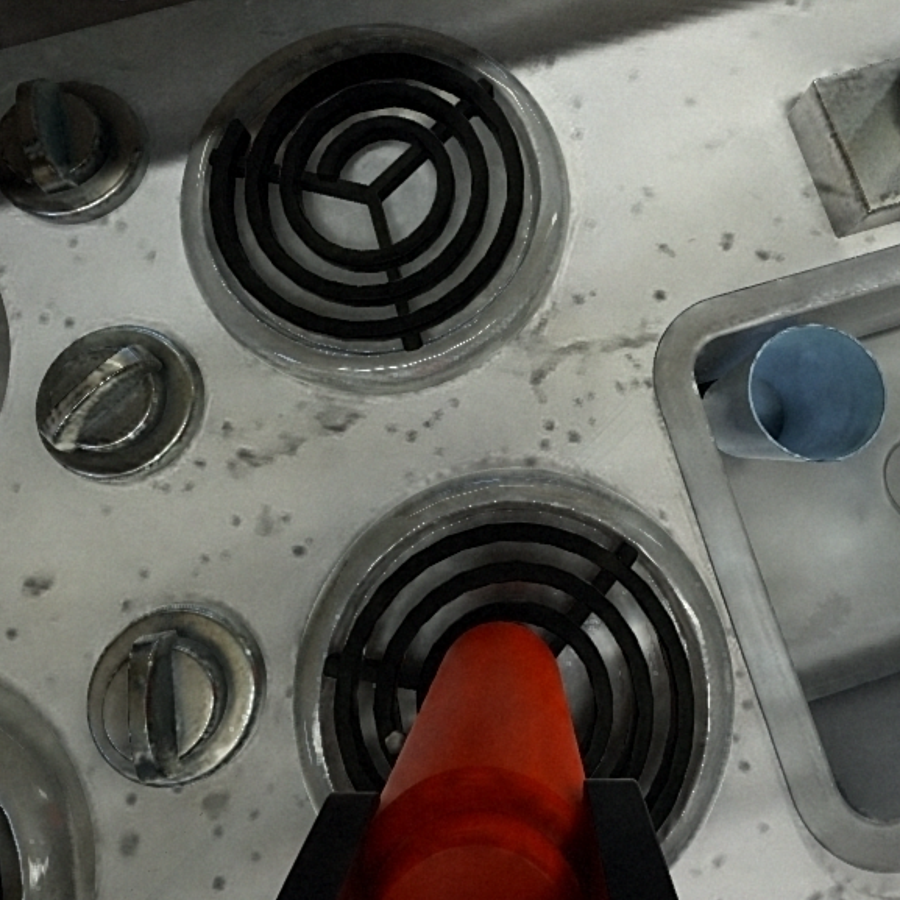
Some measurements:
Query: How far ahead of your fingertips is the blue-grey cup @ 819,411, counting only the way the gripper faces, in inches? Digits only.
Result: 5.8
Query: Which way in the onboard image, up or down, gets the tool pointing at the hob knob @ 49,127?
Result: up
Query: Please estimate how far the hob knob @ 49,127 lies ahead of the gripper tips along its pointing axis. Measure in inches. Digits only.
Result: 4.4
